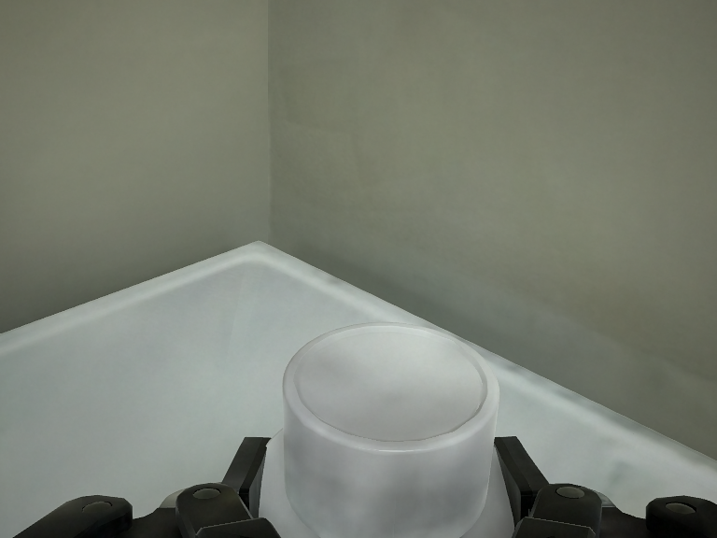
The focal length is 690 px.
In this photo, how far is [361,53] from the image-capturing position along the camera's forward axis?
854 millimetres

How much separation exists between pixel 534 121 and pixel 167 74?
45.0 centimetres

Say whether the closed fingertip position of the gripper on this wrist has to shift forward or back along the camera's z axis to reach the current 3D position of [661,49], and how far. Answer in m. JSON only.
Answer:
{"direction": "forward", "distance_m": 0.435}

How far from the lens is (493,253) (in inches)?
31.88

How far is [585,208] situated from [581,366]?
0.18 meters

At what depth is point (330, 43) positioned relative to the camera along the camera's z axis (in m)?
0.89

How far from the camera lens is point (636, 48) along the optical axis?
2.069ft

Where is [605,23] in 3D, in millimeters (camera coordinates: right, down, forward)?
(229, -227, 643)

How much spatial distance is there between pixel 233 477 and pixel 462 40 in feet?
2.25

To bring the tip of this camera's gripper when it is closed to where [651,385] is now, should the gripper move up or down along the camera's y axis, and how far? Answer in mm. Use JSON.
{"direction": "down", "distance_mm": 68}

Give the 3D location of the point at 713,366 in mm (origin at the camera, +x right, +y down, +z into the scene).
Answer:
(343, 94, 671)

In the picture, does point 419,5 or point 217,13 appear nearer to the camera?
point 419,5

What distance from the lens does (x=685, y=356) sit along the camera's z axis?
0.69 m

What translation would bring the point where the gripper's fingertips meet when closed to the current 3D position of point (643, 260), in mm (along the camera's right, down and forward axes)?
(276, -61, 505)

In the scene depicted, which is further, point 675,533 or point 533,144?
point 533,144

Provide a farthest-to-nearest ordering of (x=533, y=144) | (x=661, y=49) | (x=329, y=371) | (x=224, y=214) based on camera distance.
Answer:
1. (x=224, y=214)
2. (x=533, y=144)
3. (x=661, y=49)
4. (x=329, y=371)

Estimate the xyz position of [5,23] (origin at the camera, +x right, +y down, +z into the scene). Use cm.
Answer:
(-35.5, -24.6, 69.7)

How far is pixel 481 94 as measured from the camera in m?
0.76

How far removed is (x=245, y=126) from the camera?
0.98 meters

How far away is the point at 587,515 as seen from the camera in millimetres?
122

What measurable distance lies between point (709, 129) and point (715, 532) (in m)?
0.58

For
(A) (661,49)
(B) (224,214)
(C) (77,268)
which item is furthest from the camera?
(B) (224,214)

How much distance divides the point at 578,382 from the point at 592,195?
0.714 ft

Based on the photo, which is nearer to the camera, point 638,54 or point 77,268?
point 638,54

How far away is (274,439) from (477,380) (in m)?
0.05

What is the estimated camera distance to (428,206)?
855 mm

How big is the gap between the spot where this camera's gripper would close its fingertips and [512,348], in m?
0.68
